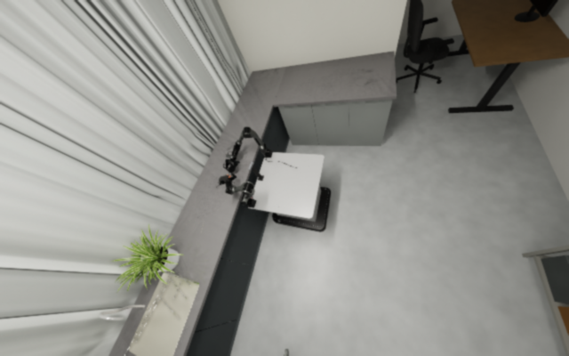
1. Distance, the spot at pixel (x=259, y=265) to the spot at pixel (x=36, y=295) (m)? Reply in plain English.
The direct distance between the spot at pixel (x=259, y=265) and the spot at pixel (x=36, y=295) works out to 1.70m.
2. The pot plant seen at (x=159, y=257) is how far from the spot at pixel (x=284, y=218) (m)? Reply in plain English.
The straight-line distance between the spot at pixel (x=284, y=218) and the pot plant seen at (x=159, y=257) is 1.32m.
3. I'd like the distance from the camera to the pot plant seen at (x=159, y=257). I need it in m. Reply in plain English.
The estimated depth of the pot plant seen at (x=159, y=257) from the camera is 1.53m.
4. The spot at pixel (x=182, y=245) to the spot at pixel (x=239, y=3), how far (m)? Reply in plain English.
The distance from the spot at pixel (x=182, y=245) to the spot at pixel (x=239, y=3) is 2.74m.
5. how far away is the spot at pixel (x=36, y=295) from the camera in this shot
I need it in m. Reply in plain English.
The spot at pixel (x=36, y=295) is at a depth of 1.09m.
6. What's the z-distance of the spot at pixel (x=284, y=218) from the camera (m)? Reply in plain English.
Judging by eye, the spot at pixel (x=284, y=218) is 2.36m from the camera.
